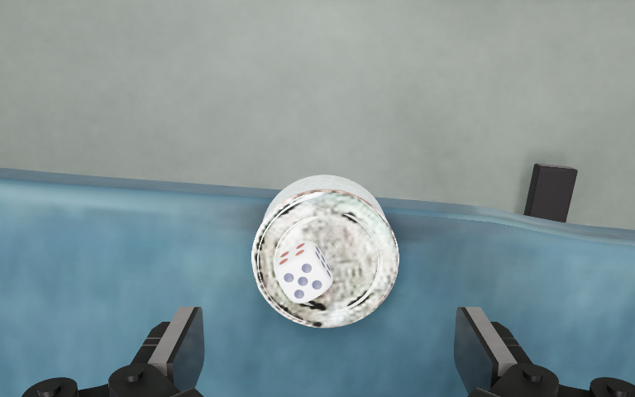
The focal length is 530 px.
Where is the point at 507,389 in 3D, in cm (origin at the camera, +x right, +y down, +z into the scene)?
(4.6, 4.6, 12.8)

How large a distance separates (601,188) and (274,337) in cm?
90.9

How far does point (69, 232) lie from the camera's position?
0.812 feet

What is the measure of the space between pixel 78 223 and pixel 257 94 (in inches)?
28.35

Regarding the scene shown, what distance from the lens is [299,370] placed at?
0.875 feet

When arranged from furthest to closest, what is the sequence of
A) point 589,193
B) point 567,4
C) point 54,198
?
1. point 589,193
2. point 567,4
3. point 54,198

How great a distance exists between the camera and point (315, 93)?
938 millimetres

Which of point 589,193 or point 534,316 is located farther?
point 589,193

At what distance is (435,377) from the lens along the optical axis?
267 mm

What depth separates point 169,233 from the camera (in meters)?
0.247

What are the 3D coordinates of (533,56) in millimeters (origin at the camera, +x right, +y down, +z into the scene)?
(375, -246, 920)

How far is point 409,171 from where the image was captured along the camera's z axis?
3.201ft

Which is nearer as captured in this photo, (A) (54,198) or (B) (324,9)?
(A) (54,198)

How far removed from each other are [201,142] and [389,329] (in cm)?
76.2

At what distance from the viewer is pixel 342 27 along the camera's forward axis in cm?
90.8

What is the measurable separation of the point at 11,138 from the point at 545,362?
3.229 feet

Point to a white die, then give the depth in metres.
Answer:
[306, 266], 0.196 metres

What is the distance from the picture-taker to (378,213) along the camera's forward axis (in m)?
0.209
